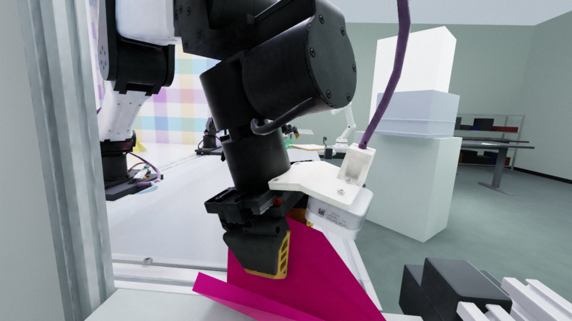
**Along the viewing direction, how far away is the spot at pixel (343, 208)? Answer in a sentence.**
By my estimate, the spot at pixel (343, 208) is 0.161 metres from the camera.

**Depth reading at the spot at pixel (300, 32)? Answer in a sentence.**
The spot at pixel (300, 32) is at a depth of 0.129 metres.

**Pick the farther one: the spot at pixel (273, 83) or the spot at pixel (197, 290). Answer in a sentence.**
For the spot at pixel (273, 83) versus the spot at pixel (197, 290), the deeper object is the spot at pixel (197, 290).

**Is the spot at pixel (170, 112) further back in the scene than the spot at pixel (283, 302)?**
yes

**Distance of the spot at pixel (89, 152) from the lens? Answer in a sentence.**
Along the camera's viewing axis, the spot at pixel (89, 152) is 0.218 metres out.

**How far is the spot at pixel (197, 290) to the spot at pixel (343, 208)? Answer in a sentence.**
Between the spot at pixel (197, 290) and the spot at pixel (343, 208), the distance is 0.154 metres.

